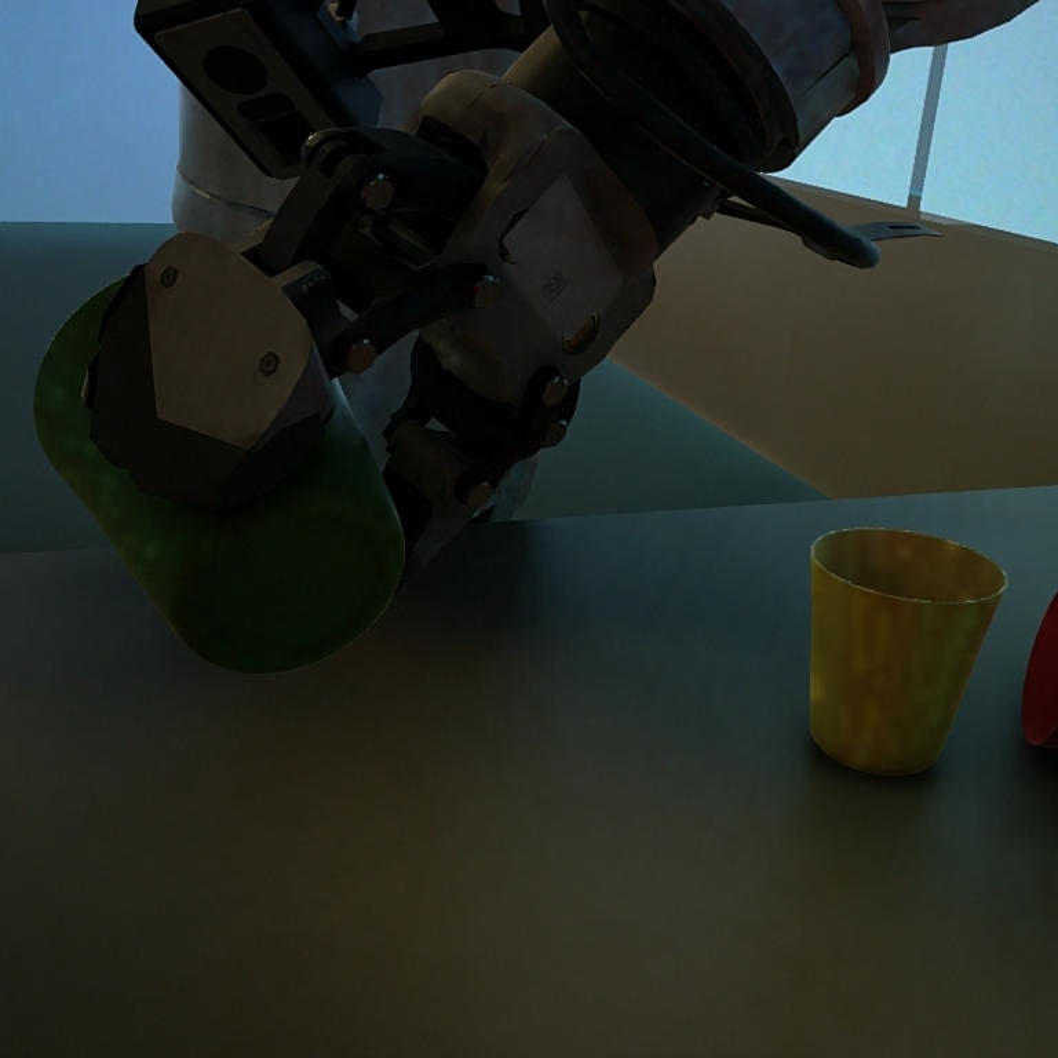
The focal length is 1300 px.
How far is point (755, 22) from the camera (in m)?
0.284
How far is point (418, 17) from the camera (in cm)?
66.6
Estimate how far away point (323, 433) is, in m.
0.263
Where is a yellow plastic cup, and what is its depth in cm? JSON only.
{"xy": [869, 631], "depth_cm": 50.6}
